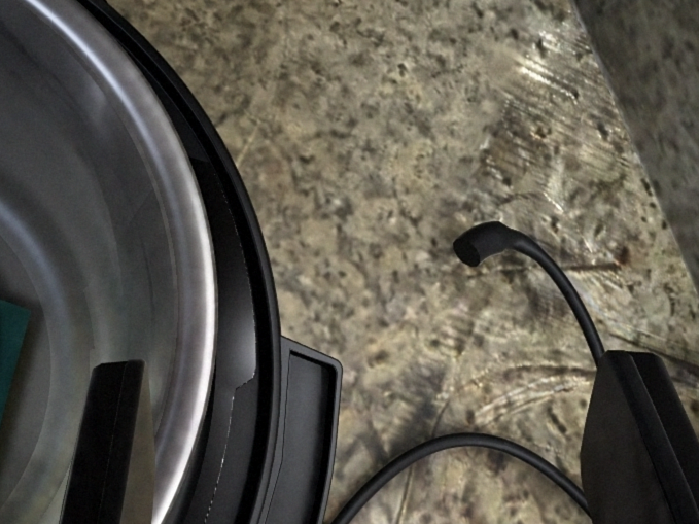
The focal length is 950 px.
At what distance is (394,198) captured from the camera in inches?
19.44

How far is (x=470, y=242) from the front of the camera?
0.460 m

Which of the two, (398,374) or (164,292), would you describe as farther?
(398,374)

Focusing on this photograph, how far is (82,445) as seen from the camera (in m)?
0.105

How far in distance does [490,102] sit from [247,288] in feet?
1.075

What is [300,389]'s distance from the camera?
9.86 inches

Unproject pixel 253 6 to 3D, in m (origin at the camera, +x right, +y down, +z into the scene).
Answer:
(-0.050, -0.133, 0.487)

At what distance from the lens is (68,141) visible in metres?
0.267

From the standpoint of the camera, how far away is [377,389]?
18.32 inches

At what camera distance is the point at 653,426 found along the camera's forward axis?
4.33 inches

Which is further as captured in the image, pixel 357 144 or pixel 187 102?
pixel 357 144

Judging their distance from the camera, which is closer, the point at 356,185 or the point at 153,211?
the point at 153,211

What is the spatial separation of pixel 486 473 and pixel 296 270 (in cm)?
13.7

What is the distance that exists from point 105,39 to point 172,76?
0.029 meters

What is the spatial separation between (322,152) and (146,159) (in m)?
0.264

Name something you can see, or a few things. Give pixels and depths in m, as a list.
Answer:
- black power cord [412, 453]: 0.457 m

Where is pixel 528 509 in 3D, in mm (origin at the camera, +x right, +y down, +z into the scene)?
(88, 122, 483)

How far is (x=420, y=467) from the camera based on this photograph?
1.526 ft
